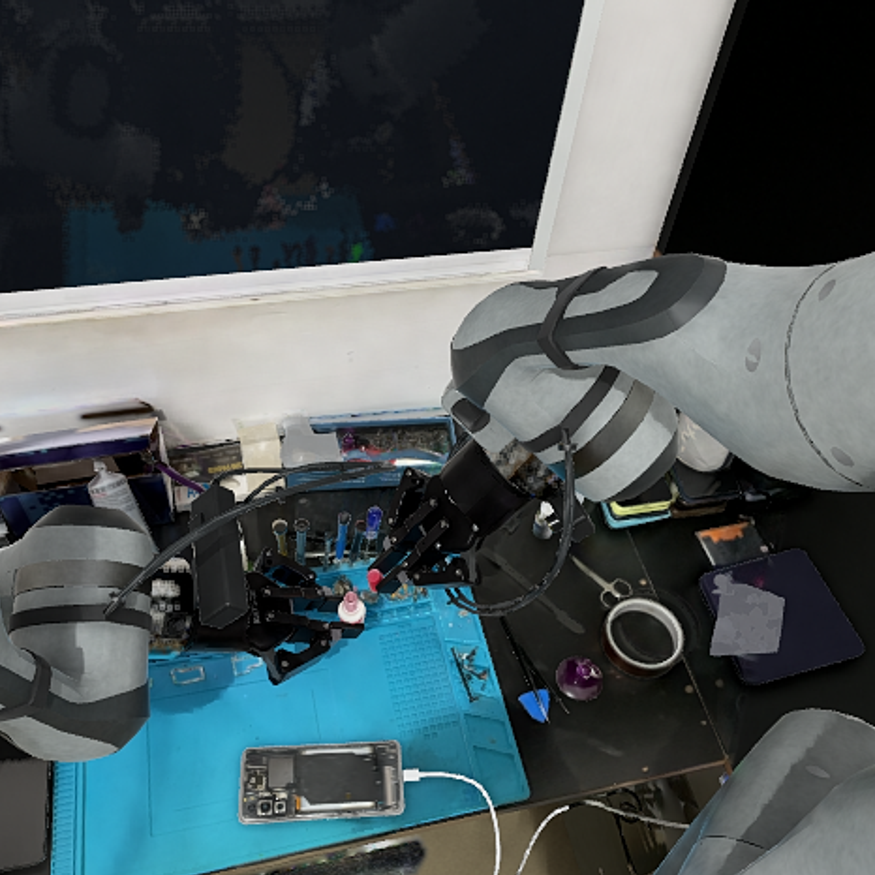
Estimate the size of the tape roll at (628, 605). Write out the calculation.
Physical span ≈ 8.9 cm
Opposite edges: (613, 608), (671, 667)
Span in pixels = √((671 − 613)² + (667 − 608)²) = 83 px
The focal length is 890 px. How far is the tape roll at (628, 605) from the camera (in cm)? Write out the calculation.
Depth = focal length × physical span / span in pixels = 890 × 8.9 / 83 = 95.4 cm
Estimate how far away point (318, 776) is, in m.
0.876
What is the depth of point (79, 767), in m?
0.868
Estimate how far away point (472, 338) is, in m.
0.607
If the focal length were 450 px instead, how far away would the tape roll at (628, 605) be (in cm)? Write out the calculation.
Depth = focal length × physical span / span in pixels = 450 × 8.9 / 83 = 48.3 cm
